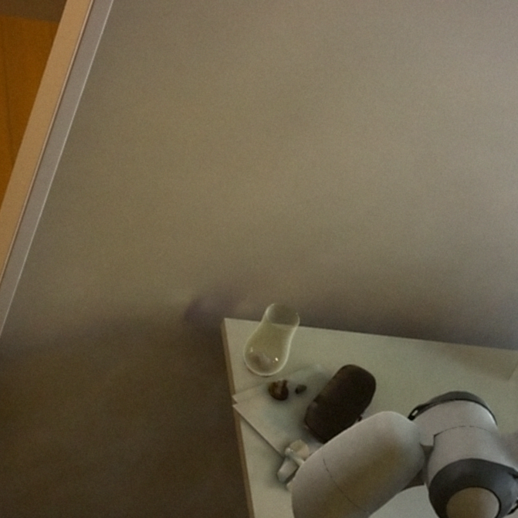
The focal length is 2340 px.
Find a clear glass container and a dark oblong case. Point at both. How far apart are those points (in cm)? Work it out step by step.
Clear glass container: pixel (269, 333), depth ≈ 367.1 cm
Dark oblong case: pixel (360, 388), depth ≈ 371.6 cm
Offset in the image plane ≈ 17.0 cm
Depth offset = 371.6 − 367.1 = 4.5 cm
Distance = √(offset in the image plane² + depth offset²) = √(17.0² + 4.5²) = 17.6 cm
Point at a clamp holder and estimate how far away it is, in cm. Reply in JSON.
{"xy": [298, 451], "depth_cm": 363.9}
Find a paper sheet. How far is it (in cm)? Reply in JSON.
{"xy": [313, 368], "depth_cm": 378.3}
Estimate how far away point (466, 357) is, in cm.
390.9
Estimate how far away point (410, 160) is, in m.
3.666
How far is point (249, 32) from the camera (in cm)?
342.8
